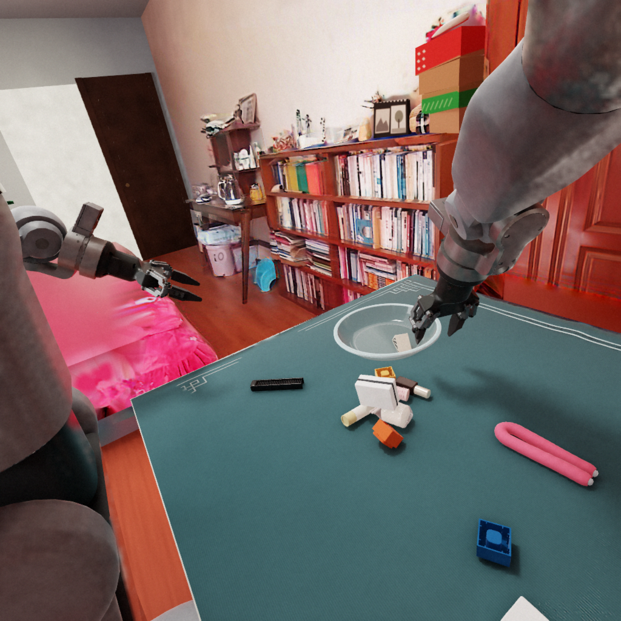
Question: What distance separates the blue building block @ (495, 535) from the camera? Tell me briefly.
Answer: Roughly 39.1cm from the viewpoint.

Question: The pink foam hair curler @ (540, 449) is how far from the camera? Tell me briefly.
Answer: 48.5cm or so.

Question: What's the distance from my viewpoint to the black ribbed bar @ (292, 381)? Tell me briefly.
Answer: It's about 71.2cm away.

